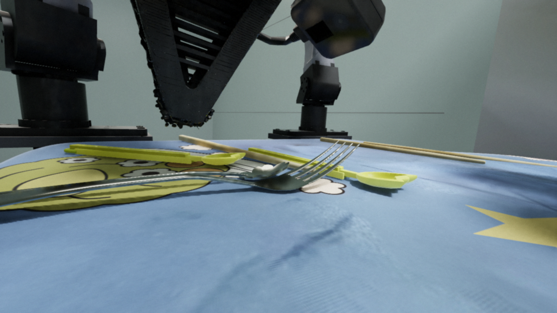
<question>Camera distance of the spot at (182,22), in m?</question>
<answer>0.09</answer>
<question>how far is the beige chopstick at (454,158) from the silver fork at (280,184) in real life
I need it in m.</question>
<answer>0.23</answer>
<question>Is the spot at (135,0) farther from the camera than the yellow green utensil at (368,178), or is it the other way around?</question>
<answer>yellow green utensil at (368,178)</answer>
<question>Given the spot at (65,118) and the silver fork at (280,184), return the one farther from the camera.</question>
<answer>spot at (65,118)</answer>
